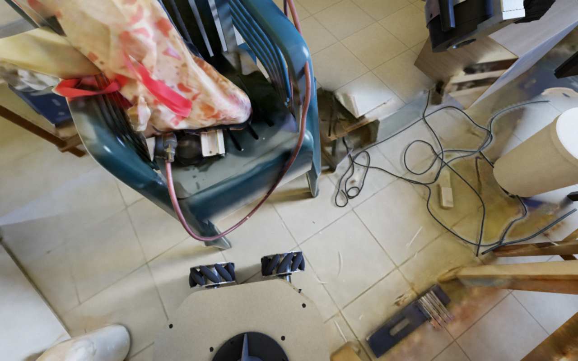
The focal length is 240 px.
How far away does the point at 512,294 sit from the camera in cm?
100.8

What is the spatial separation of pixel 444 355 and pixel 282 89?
1.187m

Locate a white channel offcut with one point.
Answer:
(216, 140)

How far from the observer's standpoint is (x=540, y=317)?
97.3 centimetres

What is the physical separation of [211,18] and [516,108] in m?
1.665

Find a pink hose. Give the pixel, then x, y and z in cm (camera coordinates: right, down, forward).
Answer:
[211,238], at (-24.3, 18.3, 74.0)

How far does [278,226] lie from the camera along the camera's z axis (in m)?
1.164

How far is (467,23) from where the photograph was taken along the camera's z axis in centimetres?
22.6

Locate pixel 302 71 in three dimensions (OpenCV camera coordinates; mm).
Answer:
(34, -267, 575)

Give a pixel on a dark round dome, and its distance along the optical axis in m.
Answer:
(190,155), 0.616 m

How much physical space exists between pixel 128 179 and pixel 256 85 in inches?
17.54

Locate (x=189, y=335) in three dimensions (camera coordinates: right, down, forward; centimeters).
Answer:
(-30.6, 48.0, 73.1)

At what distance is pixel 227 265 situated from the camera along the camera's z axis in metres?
0.967

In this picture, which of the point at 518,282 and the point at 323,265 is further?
the point at 323,265

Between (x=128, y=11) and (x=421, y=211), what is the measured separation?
49.96 inches

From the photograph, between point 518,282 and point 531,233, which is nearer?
point 518,282

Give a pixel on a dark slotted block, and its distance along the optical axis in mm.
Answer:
[390, 331], 956 mm

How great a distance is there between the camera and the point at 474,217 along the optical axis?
1.135 meters

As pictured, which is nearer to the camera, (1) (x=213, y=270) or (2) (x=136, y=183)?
(2) (x=136, y=183)

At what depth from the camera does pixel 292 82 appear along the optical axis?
597 mm

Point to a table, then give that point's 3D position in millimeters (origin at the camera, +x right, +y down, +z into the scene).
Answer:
[521,250], at (943, 285, 959)

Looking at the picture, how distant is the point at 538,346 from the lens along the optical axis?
0.447 metres
